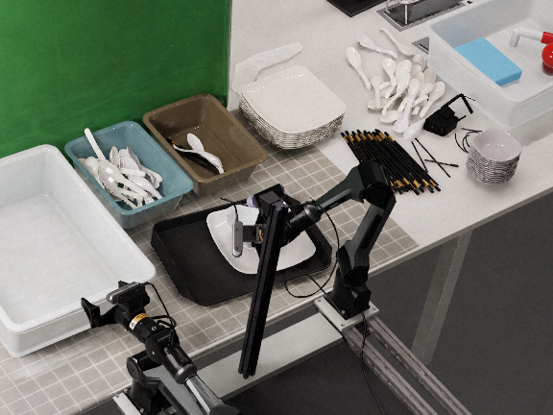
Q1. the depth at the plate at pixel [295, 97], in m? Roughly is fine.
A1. Approximately 4.6m

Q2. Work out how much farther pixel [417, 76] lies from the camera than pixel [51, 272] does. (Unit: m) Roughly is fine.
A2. Approximately 0.7m

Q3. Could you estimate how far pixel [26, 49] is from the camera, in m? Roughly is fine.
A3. Approximately 4.0m

